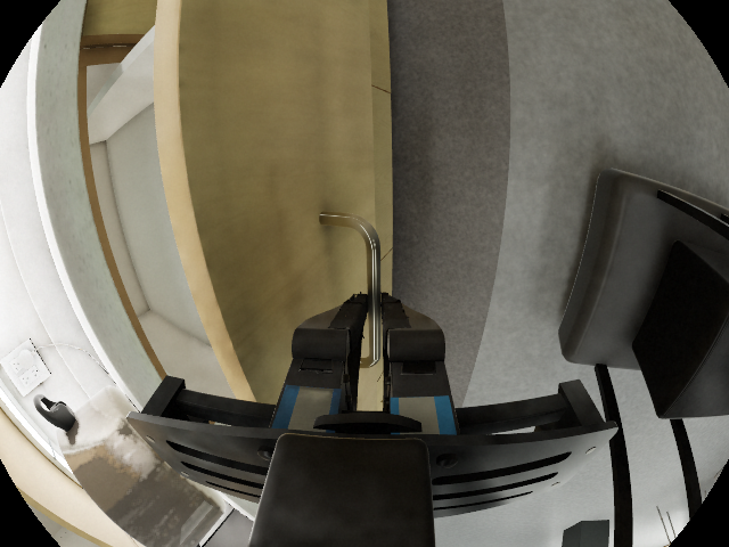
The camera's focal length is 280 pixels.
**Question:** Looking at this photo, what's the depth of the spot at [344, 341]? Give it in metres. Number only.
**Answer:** 0.084

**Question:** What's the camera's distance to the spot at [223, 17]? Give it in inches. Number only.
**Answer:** 2.4

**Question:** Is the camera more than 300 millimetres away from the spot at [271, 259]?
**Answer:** nope

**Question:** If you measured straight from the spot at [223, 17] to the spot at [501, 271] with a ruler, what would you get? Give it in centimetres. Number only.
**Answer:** 93.4

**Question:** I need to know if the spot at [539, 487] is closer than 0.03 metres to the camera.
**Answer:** nope

